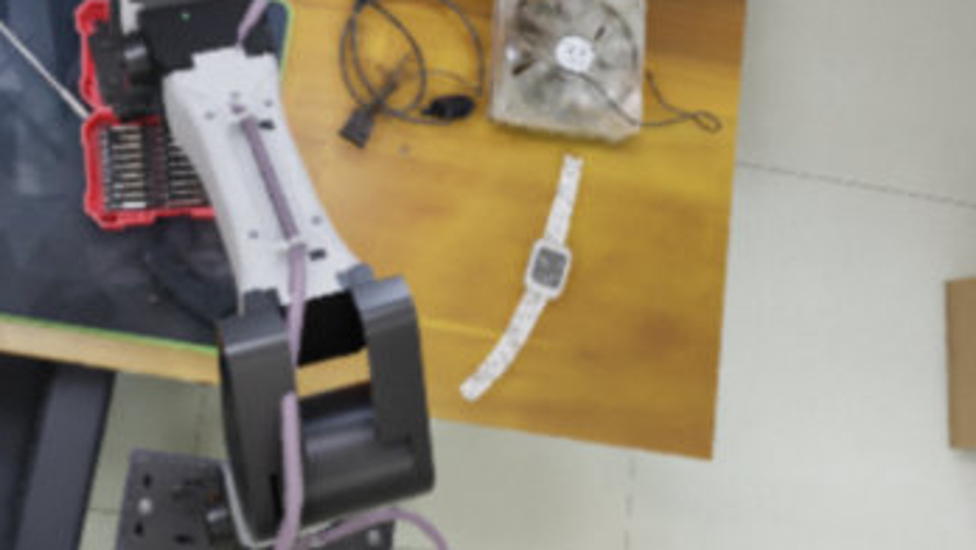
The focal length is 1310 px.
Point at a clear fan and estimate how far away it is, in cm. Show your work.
Position in the image: (576, 108)
Edge pixels: (491, 53), (642, 65)
Apparent size = sqrt((642 - 491)**2 + (65 - 53)**2) = 151 px
Actual size ~ 12.7 cm
Depth = focal length * actual size / apparent size = 1310 * 12.7 / 151 = 110.2 cm
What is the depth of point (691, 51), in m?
1.160
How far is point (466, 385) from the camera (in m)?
1.054
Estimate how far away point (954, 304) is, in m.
1.952
